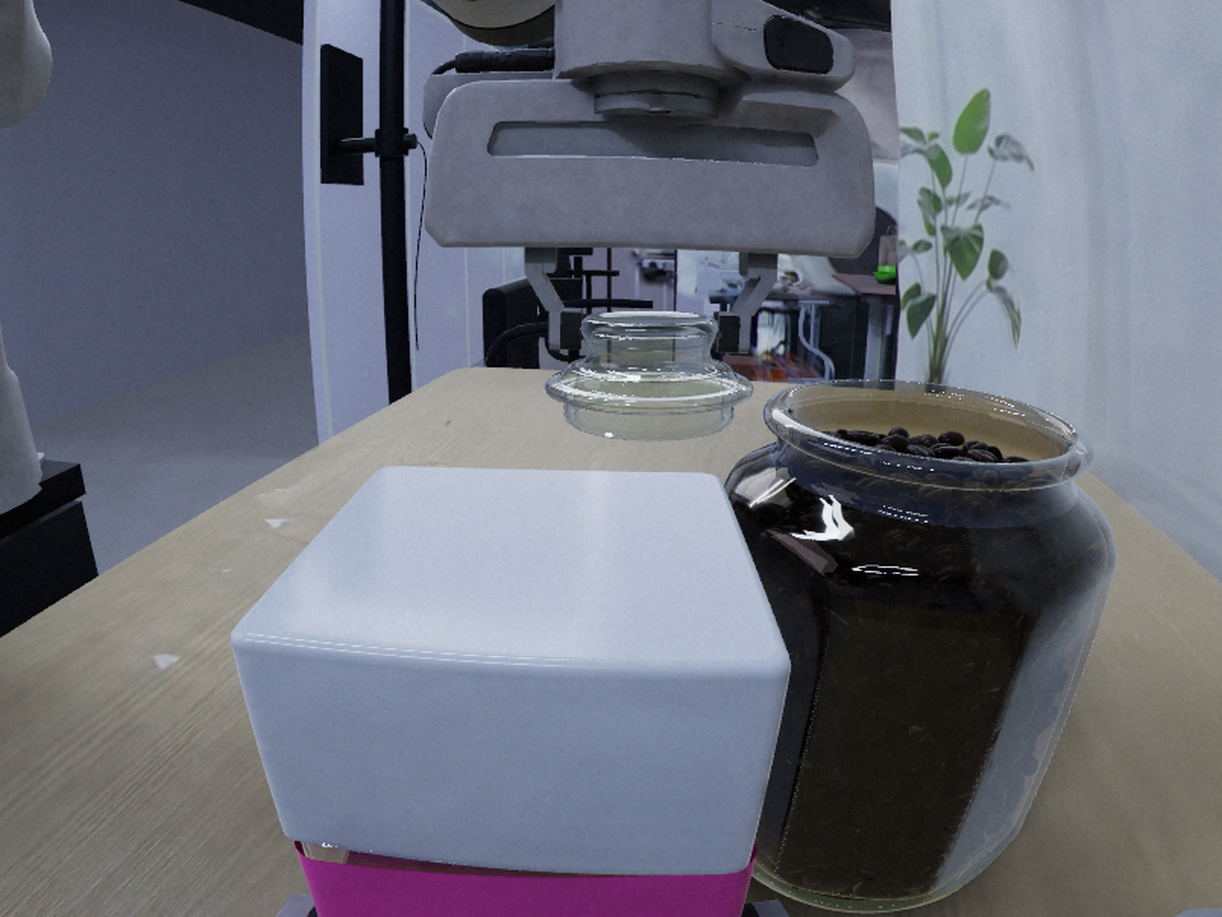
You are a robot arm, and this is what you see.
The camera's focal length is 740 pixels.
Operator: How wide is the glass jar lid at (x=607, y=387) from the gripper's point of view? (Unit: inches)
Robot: 4 inches
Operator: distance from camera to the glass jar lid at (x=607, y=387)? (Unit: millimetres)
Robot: 307 millimetres
